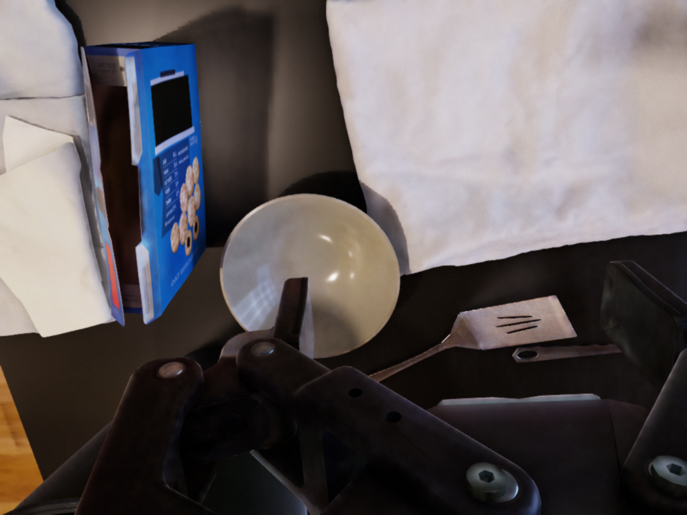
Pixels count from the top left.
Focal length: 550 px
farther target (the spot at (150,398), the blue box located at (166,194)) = the blue box located at (166,194)
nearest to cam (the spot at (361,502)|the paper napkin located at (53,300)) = the spot at (361,502)
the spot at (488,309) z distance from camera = 0.551 meters
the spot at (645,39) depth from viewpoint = 0.453 meters
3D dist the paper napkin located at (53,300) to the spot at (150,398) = 0.511 meters
